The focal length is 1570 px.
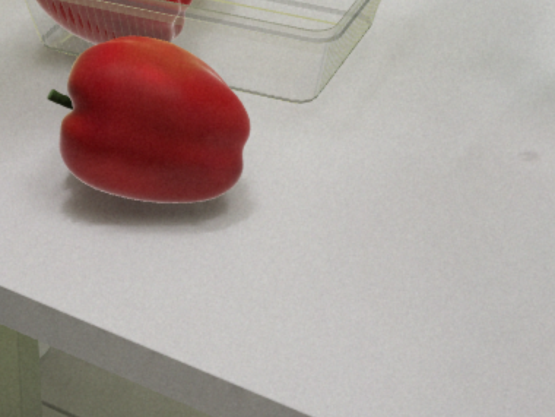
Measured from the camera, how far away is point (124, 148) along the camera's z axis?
2.527 ft

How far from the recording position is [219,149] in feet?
2.56

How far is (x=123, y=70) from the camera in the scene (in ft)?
2.52

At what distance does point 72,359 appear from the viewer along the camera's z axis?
1.87m
